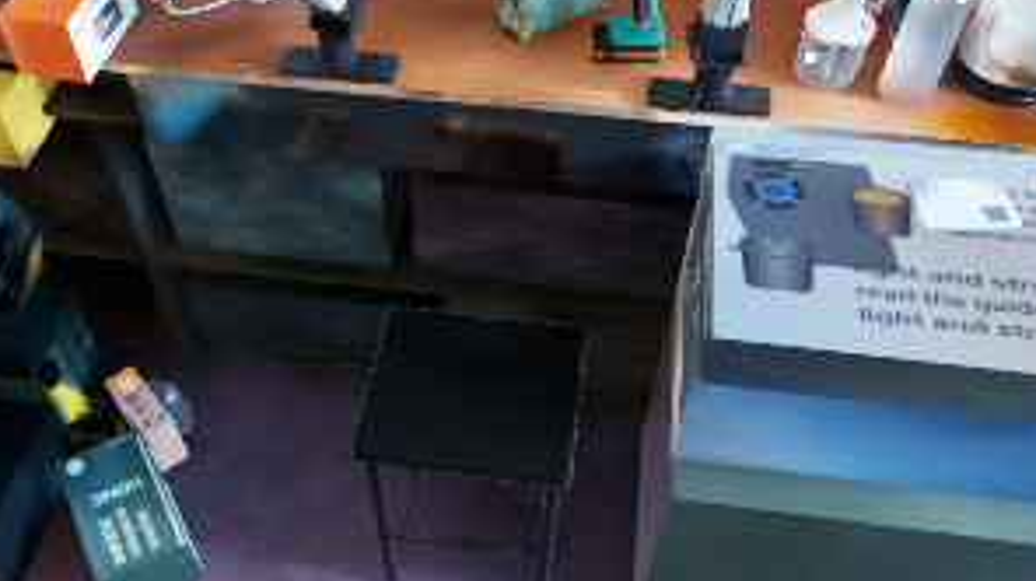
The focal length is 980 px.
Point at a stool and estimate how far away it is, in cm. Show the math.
Location: (442, 418)
Opposite edges: (353, 436), (573, 467)
Span in pixels = √((573 - 353)² + (467 - 436)²) = 222 px
True span ≈ 39.1 cm
Depth = focal length · true span / span in pixels = 980 · 39.1 / 222 = 172.6 cm
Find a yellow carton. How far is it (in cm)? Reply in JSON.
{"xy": [1, 106], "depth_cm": 171.7}
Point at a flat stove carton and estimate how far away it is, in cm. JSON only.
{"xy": [855, 309], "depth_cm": 139.5}
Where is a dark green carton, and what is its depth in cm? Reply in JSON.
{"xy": [859, 544], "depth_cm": 169.2}
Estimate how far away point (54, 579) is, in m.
2.199
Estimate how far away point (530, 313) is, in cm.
220.1
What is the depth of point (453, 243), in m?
2.061
